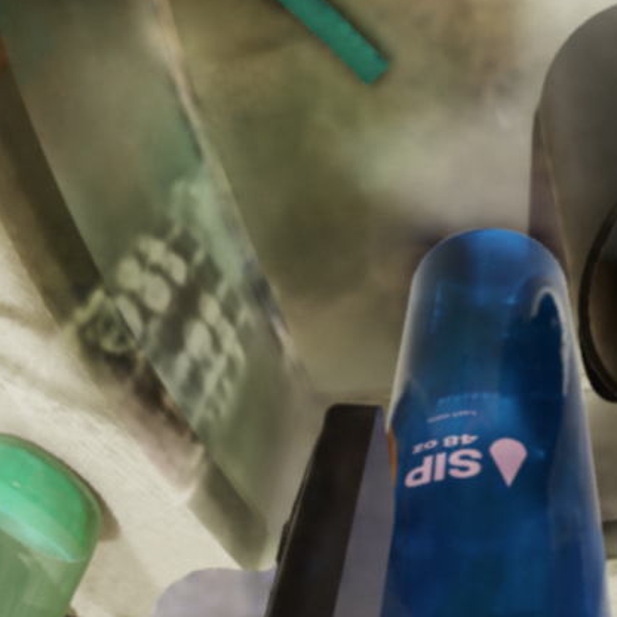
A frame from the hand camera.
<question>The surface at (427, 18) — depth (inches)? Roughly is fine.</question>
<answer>10</answer>
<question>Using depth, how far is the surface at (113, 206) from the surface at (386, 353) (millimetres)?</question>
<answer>209</answer>
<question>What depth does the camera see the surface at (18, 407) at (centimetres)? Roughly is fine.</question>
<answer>28</answer>
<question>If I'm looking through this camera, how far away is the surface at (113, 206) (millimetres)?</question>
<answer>271</answer>
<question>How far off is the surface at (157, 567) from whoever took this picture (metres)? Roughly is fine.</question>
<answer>0.36</answer>
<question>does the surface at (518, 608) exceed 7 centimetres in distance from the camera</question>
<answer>yes</answer>
